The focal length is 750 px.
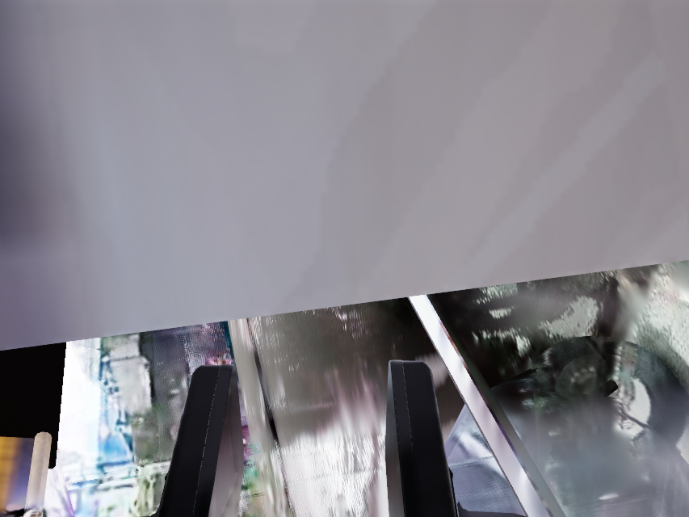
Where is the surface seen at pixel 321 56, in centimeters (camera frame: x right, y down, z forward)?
(-0.2, -2.2, 8.2)

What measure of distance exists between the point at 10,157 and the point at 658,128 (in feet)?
0.257

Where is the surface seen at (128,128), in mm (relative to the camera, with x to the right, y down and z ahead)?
(-23, -14, 80)

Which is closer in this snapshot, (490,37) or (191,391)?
(490,37)

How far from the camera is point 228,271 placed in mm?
92

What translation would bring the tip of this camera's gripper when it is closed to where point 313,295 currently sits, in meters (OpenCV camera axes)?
(0.001, -0.019, -0.022)

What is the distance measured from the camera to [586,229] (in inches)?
4.03

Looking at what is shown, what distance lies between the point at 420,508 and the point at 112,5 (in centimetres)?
6.5

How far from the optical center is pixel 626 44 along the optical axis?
90 mm

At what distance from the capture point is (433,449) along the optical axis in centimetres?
9.6

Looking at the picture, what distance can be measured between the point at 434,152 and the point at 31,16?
47mm

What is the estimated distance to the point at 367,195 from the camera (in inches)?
3.60

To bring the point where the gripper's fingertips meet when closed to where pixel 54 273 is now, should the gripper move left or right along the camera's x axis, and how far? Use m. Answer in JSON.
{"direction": "left", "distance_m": 0.029}

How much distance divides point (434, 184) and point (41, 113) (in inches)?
1.80

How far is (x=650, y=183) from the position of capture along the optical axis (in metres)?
0.101

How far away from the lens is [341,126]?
8.6cm

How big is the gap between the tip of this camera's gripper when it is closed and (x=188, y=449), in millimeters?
27

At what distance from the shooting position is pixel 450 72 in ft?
0.283

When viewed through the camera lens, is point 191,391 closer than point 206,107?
No

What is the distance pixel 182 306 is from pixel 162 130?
2.3 centimetres

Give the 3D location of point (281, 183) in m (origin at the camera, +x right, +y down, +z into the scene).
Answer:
(-0.007, -0.009, 0.088)

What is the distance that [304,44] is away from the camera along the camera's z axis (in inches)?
3.17

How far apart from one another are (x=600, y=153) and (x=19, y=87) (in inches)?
2.73
